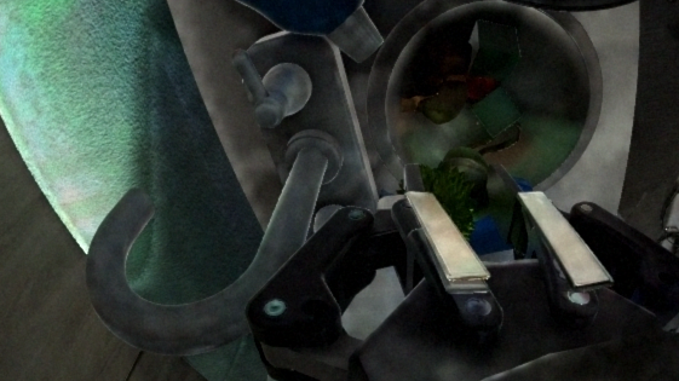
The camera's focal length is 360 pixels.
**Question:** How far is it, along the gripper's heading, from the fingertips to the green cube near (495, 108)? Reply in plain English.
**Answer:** The along-axis distance from the fingertips to the green cube near (495, 108) works out to 104mm.

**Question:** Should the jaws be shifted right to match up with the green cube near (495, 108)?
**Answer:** Yes

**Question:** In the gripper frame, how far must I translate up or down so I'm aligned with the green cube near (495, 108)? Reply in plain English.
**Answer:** Viewed through the wrist-mounted camera, the green cube near (495, 108) is displaced vertically from the gripper's boresight by 12mm up.

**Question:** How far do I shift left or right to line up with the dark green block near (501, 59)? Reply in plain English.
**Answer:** The lateral shift required before the jaws line up with the dark green block near (501, 59) is 48mm to the right.

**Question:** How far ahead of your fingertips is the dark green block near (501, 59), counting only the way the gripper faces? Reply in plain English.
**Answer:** The dark green block near (501, 59) lies ahead of the gripper tips, along the gripper axis, by 85mm.

